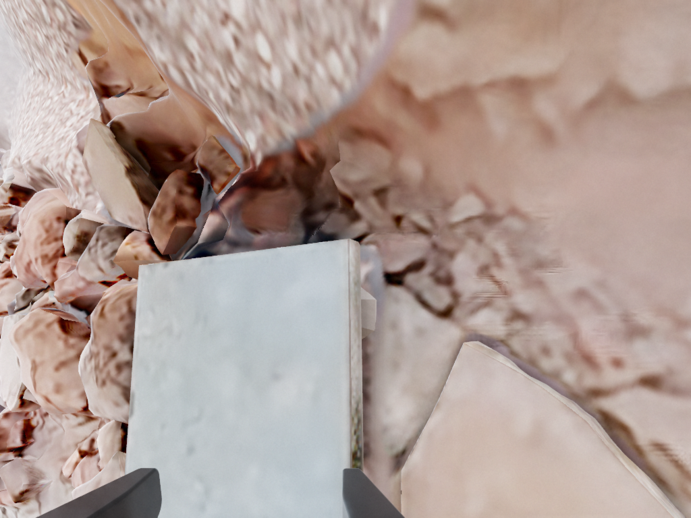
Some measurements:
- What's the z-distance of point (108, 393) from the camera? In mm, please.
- 205 millimeters
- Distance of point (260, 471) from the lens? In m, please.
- 0.152 meters
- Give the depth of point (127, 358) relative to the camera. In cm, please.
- 20.4 centimeters
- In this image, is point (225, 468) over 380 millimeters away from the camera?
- no
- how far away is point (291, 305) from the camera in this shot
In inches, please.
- 6.1 inches
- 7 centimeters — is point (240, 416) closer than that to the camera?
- no
